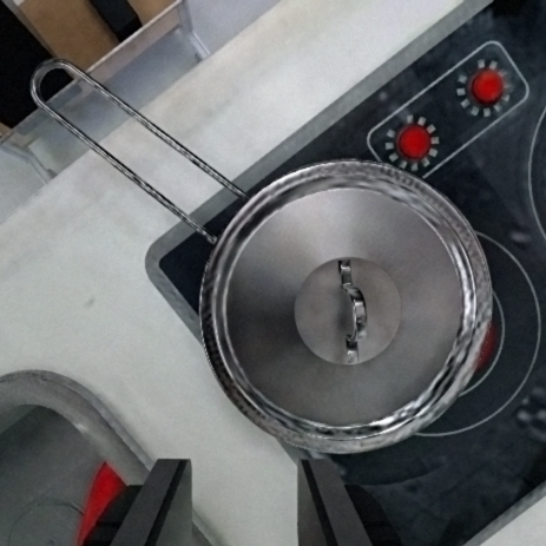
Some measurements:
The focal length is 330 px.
Q: Tell me the horizontal and vertical moves to align the end effector with the silver pot at <61, 119>.
A: Just 2.2 in to the left and 3.8 in up.
Q: What's the sideways correction so the jaws line up with the silver lid?
A: 1.1 in to the right, roughly.
Q: I need to line up with pixel <530, 462>. How far sideways?
A: My estimate is 4.9 in to the right.
Q: How far above or below the gripper's pointing line does the silver lid sit in the in-hand camera?
A: Shift 1.1 in up to line up.
Q: Where does pixel <66, 198> lie vertically with respect to the gripper's line of approach, according to the wrist camera?
A: Looks like 3.2 in up.
Q: Report fingertip-to-pixel <262, 486> range.
A: About 3.6 in straight-line.
